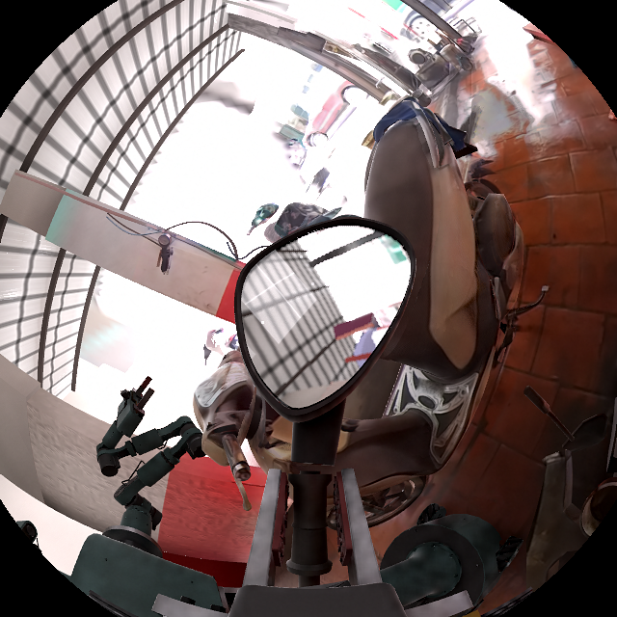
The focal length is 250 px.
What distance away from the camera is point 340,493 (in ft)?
0.26

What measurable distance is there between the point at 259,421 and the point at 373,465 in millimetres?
349

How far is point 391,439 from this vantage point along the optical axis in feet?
2.40

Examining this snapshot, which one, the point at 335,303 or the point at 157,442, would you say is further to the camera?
the point at 157,442

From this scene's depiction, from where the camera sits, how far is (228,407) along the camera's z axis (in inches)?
19.81

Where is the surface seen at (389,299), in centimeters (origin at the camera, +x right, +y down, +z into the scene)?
(4.2, -0.5, 12.4)

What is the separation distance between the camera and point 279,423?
1.850 ft

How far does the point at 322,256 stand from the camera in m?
0.15

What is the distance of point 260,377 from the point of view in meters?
0.10

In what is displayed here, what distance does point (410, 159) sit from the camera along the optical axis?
609 mm

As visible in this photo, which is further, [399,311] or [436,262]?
[436,262]

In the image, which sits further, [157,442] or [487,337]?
[487,337]

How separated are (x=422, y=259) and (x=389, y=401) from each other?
730mm

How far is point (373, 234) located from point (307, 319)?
85mm

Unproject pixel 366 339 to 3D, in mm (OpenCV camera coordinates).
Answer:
(26, 14, 110)

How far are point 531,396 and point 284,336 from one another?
1.670 feet

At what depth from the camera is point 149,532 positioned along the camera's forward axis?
38.0 cm
